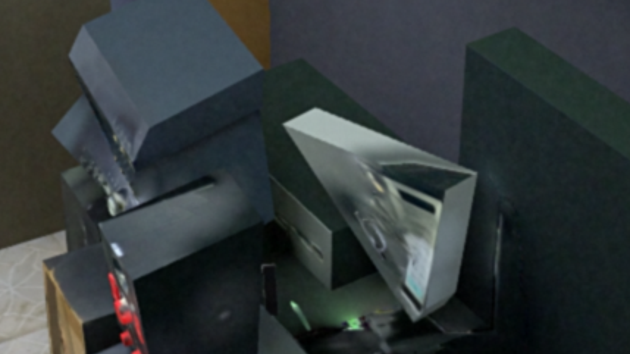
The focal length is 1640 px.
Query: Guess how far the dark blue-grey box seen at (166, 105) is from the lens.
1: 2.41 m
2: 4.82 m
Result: 1
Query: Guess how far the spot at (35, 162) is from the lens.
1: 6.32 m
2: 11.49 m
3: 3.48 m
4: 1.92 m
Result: 3
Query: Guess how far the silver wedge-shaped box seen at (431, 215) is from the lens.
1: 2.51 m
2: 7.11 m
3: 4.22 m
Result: 1
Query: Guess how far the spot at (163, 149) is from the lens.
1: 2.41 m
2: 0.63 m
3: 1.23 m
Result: 1
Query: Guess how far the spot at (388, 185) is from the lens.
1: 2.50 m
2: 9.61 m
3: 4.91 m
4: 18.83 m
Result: 1
